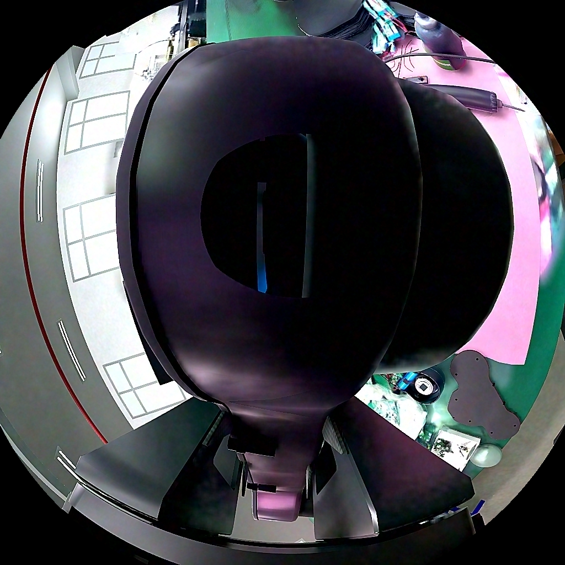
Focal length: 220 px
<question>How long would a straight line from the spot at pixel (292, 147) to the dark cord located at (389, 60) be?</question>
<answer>Roughly 42.8 centimeters</answer>
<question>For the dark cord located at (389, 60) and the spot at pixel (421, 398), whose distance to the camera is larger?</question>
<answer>The spot at pixel (421, 398)</answer>
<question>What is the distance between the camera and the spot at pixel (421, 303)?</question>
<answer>Roughly 2.3 centimeters</answer>
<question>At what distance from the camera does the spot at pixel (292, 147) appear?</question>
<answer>Roughly 3.5 centimeters</answer>
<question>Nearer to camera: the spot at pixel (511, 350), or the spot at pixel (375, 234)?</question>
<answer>The spot at pixel (375, 234)</answer>
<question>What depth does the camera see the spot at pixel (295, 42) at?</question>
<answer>Roughly 1.4 centimeters</answer>
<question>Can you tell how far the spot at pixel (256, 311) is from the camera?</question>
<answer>Roughly 1.9 centimeters</answer>
